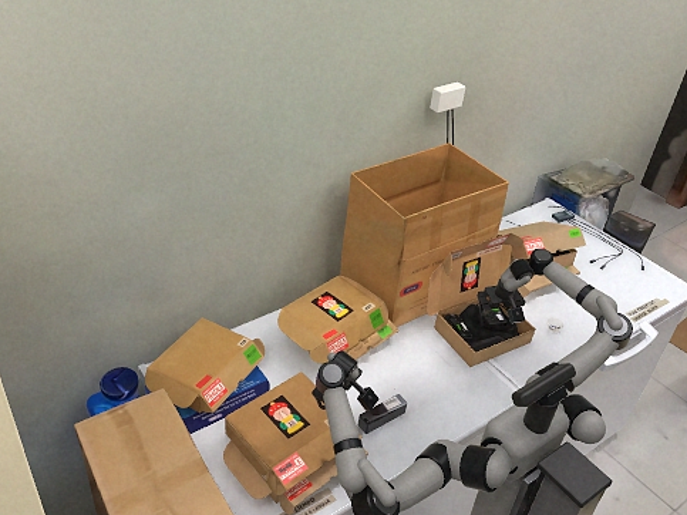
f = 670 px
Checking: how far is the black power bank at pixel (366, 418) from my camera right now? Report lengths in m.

1.98

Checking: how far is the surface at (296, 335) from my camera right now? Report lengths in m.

2.12

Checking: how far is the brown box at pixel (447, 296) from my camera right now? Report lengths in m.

2.32

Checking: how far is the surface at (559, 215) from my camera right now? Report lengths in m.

2.97

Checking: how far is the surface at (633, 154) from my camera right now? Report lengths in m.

3.60

